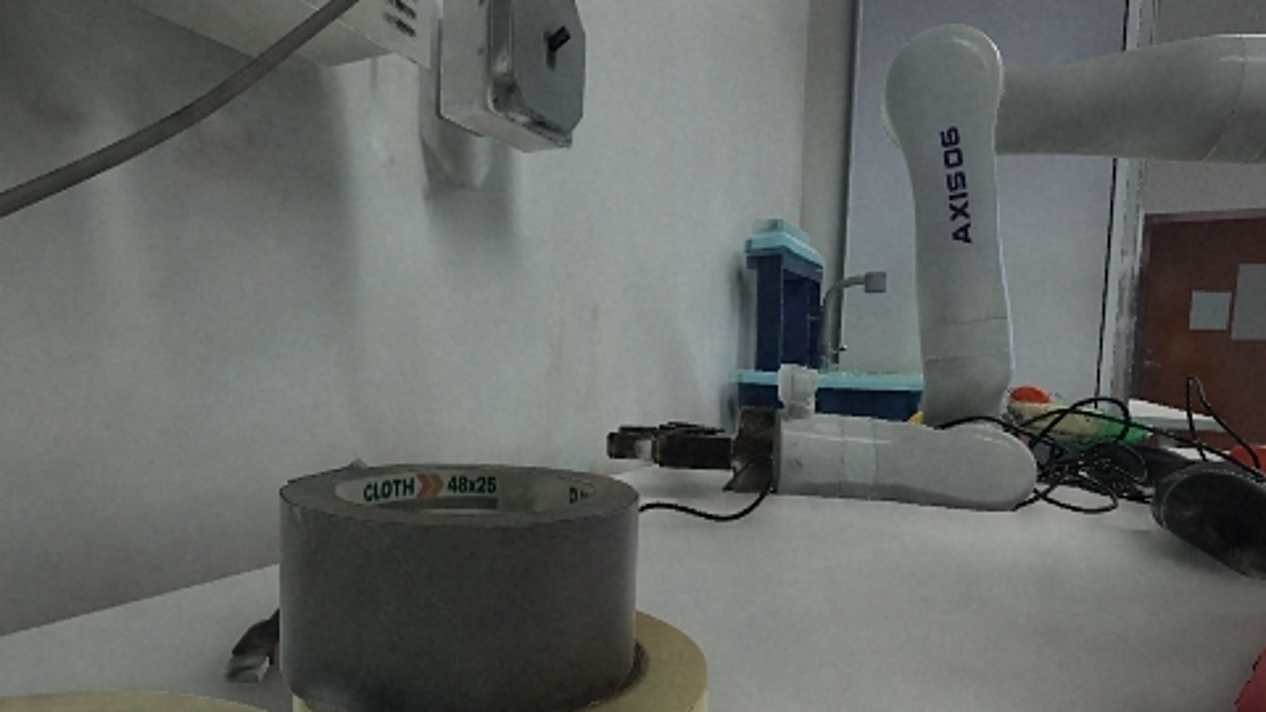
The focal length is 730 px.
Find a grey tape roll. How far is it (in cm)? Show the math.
Position in the image: (365, 623)
Opposite edges: (279, 589), (635, 602)
Span in the image = √((635 − 279)² + (602 − 589)²) = 356 px
Real span ≈ 9.1 cm
Depth = focal length × real span / span in the image = 730 × 9.1 / 356 = 18.7 cm
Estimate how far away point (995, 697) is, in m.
0.253
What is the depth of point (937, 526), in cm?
53.2
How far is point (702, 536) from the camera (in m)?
0.476
